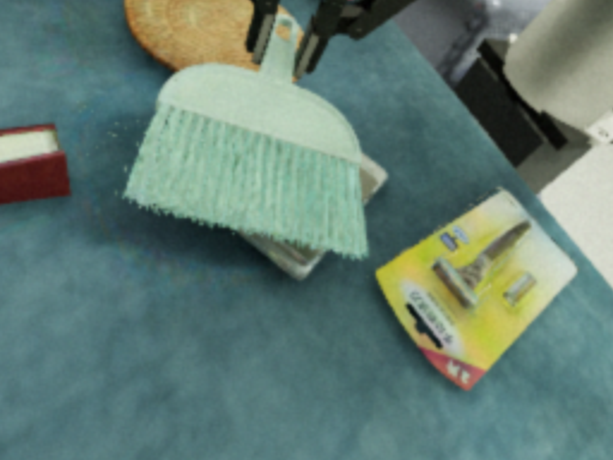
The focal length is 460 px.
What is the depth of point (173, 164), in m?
0.230
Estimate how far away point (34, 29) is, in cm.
32.9
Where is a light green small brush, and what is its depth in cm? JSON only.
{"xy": [264, 195], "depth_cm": 24.3}
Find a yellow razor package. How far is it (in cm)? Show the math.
Location: (448, 286)
Endpoints: (433, 231), (519, 332)
Size in pixels = √((519 - 433)² + (332 - 231)²) = 133 px
Real size ≈ 9.5 cm
Depth = focal length × real size / size in pixels = 460 × 9.5 / 133 = 32.9 cm
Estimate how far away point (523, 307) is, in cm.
34.9
